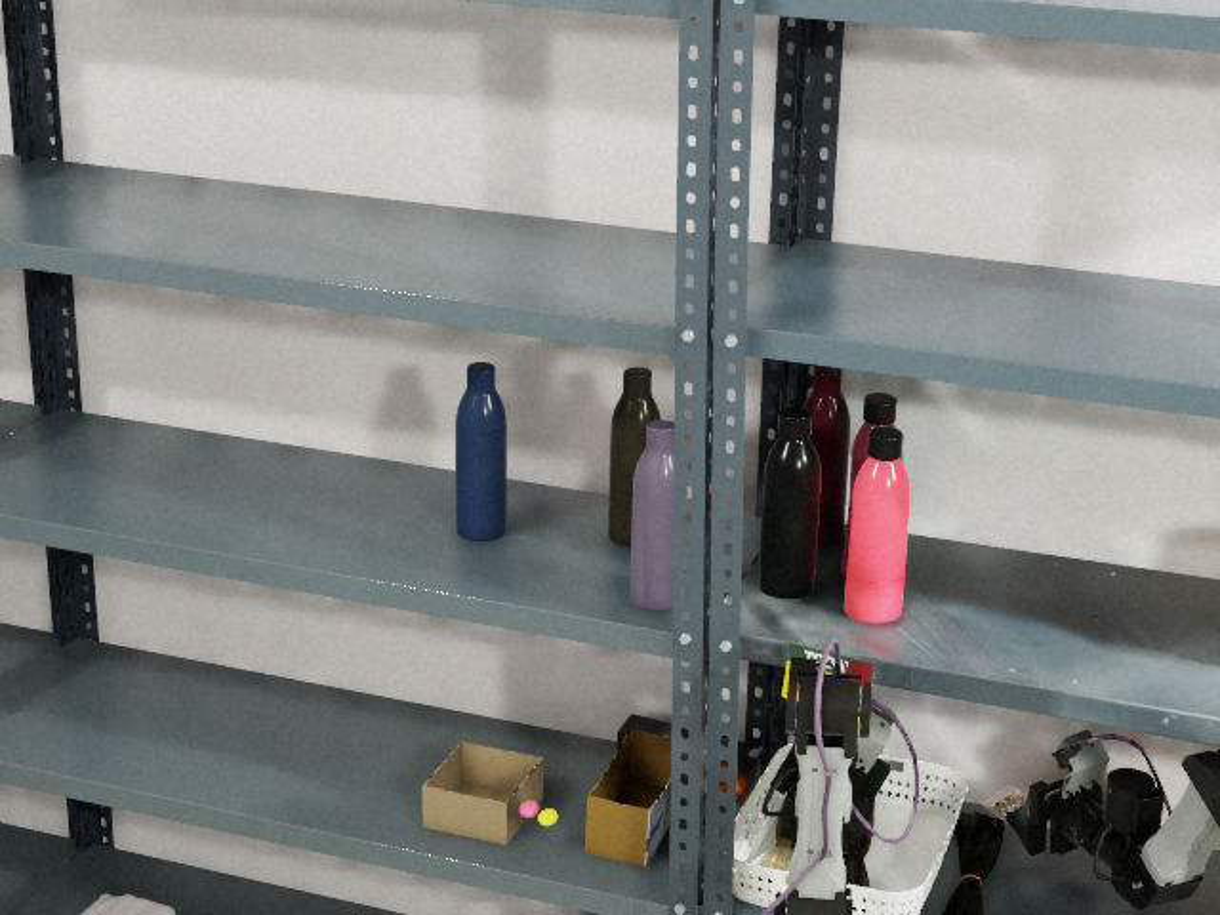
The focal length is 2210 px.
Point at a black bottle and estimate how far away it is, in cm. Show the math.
Pixel: (786, 511)
Opposite edges: (786, 598), (796, 408)
Apparent span = sqrt((796 - 786)^2 + (598 - 408)^2) = 190 px
Actual span ≈ 23.6 cm
Distance from the camera = focal length * actual span / apparent span = 2210 * 23.6 / 190 = 274.5 cm
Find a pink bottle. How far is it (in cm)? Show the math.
Pixel: (875, 565)
Opposite edges: (871, 623), (884, 461)
Apparent span = sqrt((884 - 871)^2 + (623 - 461)^2) = 163 px
Actual span ≈ 20.1 cm
Distance from the camera = focal length * actual span / apparent span = 2210 * 20.1 / 163 = 272.5 cm
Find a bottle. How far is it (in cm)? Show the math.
Pixel: (483, 435)
Opposite edges: (481, 362), (481, 541)
Apparent span = 541 - 362 = 179 px
Actual span ≈ 23.7 cm
Distance from the camera = focal length * actual span / apparent span = 2210 * 23.7 / 179 = 292.6 cm
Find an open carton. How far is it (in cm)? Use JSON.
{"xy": [462, 790], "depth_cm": 301.4}
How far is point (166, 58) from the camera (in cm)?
303.7
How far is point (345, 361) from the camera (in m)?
3.105
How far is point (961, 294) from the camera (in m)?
2.586
